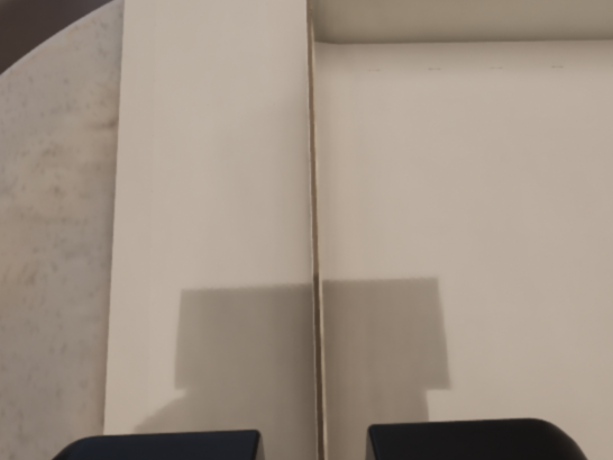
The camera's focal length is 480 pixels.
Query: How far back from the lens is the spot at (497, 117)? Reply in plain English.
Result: The camera sees the spot at (497, 117) at a depth of 194 mm.
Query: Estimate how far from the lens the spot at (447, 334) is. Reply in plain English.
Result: The z-distance from the camera to the spot at (447, 334) is 170 mm.
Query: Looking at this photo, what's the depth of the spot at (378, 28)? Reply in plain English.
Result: The camera is separated from the spot at (378, 28) by 196 mm.
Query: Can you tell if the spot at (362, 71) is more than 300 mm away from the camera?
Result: no
